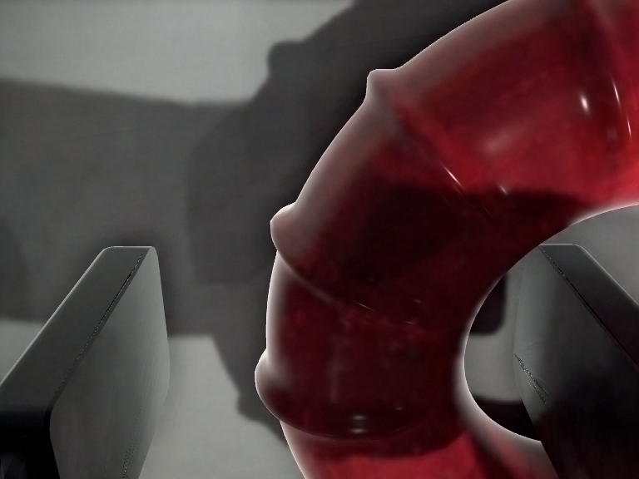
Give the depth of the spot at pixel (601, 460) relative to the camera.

63 millimetres

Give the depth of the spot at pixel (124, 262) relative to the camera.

78 millimetres

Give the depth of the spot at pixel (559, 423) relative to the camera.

74 millimetres

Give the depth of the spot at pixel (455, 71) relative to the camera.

66 millimetres

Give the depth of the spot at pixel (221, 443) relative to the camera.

111 millimetres

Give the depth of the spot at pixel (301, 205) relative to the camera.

76 millimetres

